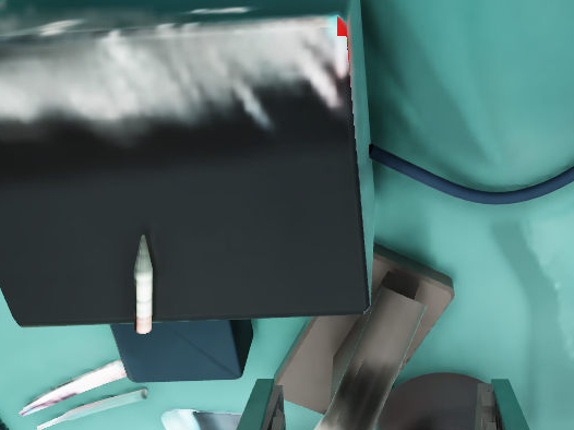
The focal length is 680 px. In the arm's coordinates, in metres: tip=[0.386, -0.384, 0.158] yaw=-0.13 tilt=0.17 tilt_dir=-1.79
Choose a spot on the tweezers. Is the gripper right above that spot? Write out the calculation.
Tweezers: pixel (61, 392)
Spot straight below the gripper: (387, 127)
Offset right in the image ≈ -0.192 m
Offset up in the image ≈ -0.164 m
Image right, in the arm's axes = (cos(yaw), sin(yaw)) = (cos(-0.13), sin(-0.13)) = (0.992, -0.130)
Image up, in the arm's axes = (-sin(yaw), cos(yaw)) = (0.130, 0.992)
Move = offset right × image right + offset up × image up = -0.192 × (0.992, -0.130) + (-0.164) × (0.130, 0.992) = (-0.212, -0.138) m
Target = tip + move = (0.386, -0.384) + (-0.212, -0.138) = (0.174, -0.522) m
Distance to move = √((-0.212)² + (-0.138)²) = 0.253 m
Lined up (within 0.02 m)? 0.253 ≥ 0.02, so no
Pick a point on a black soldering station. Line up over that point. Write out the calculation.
Black soldering station: pixel (191, 129)
Spot straight below the gripper: (387, 127)
Offset right in the image ≈ -0.063 m
Offset up in the image ≈ 0.037 m
Image right, in the arm's axes = (cos(yaw), sin(yaw)) = (cos(-0.13), sin(-0.13)) = (0.992, -0.130)
Image up, in the arm's axes = (-sin(yaw), cos(yaw)) = (0.130, 0.992)
Move = offset right × image right + offset up × image up = -0.063 × (0.992, -0.130) + 0.037 × (0.130, 0.992) = (-0.058, 0.045) m
Target = tip + move = (0.386, -0.384) + (-0.058, 0.045) = (0.328, -0.339) m
Distance to move = √((-0.058)² + 0.045²) = 0.073 m
Lined up before moving (within 0.02 m)? 0.073 ≥ 0.02, so no
